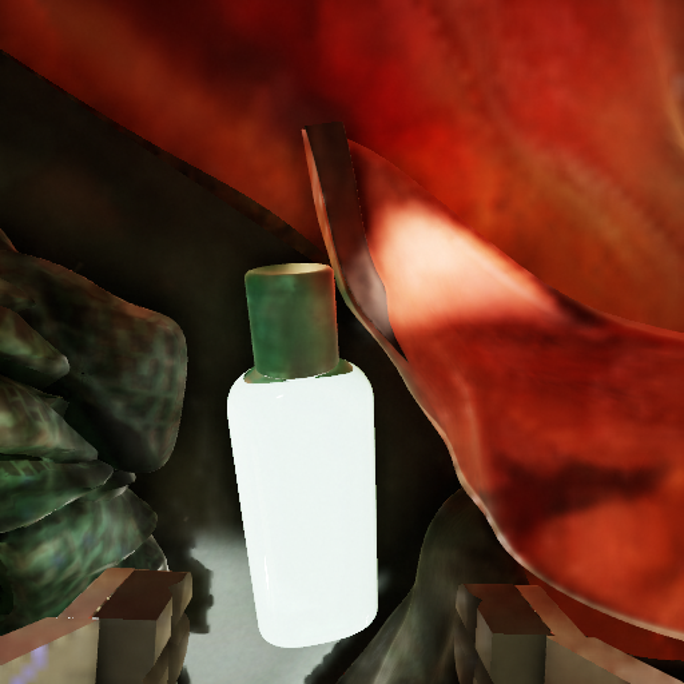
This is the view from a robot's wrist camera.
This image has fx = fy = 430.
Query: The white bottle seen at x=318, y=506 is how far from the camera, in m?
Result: The camera is 0.117 m from the white bottle seen at x=318, y=506.
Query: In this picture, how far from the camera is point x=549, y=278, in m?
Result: The camera is 0.142 m from point x=549, y=278.
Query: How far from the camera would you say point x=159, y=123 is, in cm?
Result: Estimated at 10.7 cm.
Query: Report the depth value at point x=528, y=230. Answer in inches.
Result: Roughly 5.3 in.
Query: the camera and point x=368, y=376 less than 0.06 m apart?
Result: nope
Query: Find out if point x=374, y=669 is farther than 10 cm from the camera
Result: yep
